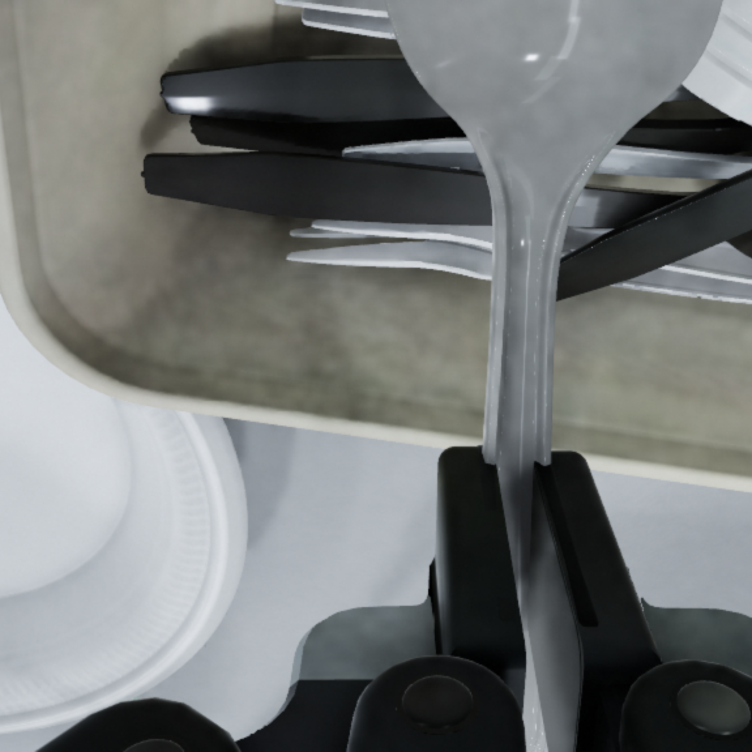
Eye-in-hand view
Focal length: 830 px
Compared with the fingertips, the white plastic fork at <744, 56> sits off to the side by 0.044 m to the right.
The sideways correction needed to align the end effector with the black plastic utensil at <381, 200> is 0.019 m to the left.
According to the wrist camera, the black plastic utensil at <381, 200> sits relative to the claw's center line at 0.027 m up.
Measured in the wrist cam image, the white plastic fork at <744, 56>'s vertical distance from the end effector's aim line is 0.053 m up.
The approach-axis offset between the TCP and the black plastic utensil at <381, 200> is 0.074 m.
